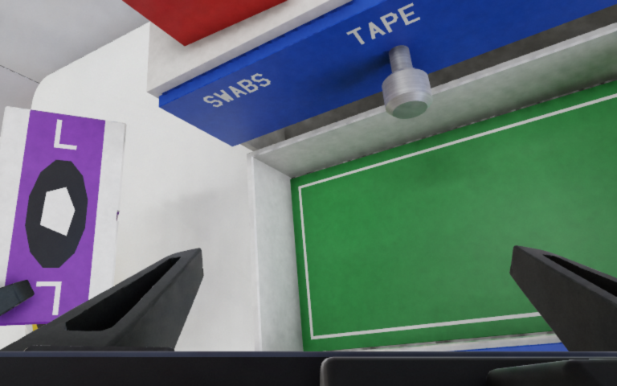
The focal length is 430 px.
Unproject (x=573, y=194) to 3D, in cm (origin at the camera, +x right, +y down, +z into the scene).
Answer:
(14.3, 0.1, 23.1)

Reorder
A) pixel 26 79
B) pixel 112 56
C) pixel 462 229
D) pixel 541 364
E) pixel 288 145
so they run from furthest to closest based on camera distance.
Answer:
pixel 26 79 → pixel 112 56 → pixel 288 145 → pixel 462 229 → pixel 541 364

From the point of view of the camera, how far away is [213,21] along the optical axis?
209mm

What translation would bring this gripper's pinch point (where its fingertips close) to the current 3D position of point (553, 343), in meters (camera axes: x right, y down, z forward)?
(0.085, 0.041, 0.050)

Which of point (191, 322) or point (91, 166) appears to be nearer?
point (91, 166)

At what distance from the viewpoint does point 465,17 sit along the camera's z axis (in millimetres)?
192

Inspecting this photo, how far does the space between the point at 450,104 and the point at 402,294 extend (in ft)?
0.39

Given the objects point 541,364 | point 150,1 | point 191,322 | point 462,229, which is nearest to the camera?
point 541,364

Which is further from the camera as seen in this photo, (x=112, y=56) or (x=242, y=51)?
(x=112, y=56)

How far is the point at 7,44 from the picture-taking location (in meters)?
0.56

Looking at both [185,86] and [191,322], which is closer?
[185,86]

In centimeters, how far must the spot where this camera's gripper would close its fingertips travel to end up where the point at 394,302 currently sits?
15.3

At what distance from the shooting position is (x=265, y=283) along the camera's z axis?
270 millimetres

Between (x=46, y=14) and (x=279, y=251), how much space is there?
0.45 m

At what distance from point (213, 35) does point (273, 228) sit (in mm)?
132

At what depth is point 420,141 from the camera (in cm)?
28.3

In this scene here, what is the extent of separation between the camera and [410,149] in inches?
11.22

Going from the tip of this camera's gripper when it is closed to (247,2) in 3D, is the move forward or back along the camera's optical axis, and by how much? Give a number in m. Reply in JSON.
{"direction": "forward", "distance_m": 0.074}

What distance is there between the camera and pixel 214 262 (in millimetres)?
372

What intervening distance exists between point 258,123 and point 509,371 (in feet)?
0.82

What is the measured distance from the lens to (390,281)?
0.882 feet

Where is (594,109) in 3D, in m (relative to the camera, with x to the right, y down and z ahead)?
(0.158, -0.046, 0.236)

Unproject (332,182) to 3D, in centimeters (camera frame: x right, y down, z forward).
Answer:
(1.7, -0.8, 30.9)

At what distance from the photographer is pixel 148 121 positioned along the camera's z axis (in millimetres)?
473

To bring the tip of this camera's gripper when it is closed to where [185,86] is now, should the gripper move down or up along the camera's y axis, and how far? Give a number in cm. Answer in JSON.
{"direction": "up", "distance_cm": 7.8}

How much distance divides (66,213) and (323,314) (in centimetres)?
17.3

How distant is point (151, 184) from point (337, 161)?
22.5cm
